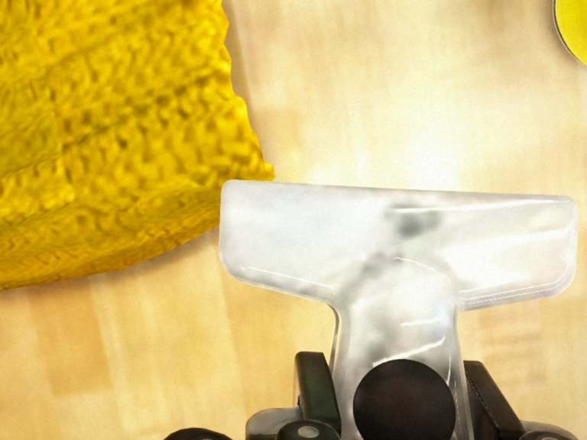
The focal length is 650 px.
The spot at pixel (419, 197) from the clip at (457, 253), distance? ~1.6 cm
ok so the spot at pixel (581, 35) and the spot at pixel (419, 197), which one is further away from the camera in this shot The spot at pixel (581, 35)
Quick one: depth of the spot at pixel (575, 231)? ~15.6 cm
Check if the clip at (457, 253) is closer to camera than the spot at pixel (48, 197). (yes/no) Yes
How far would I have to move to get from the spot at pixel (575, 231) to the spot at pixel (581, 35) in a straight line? ~10.6 cm
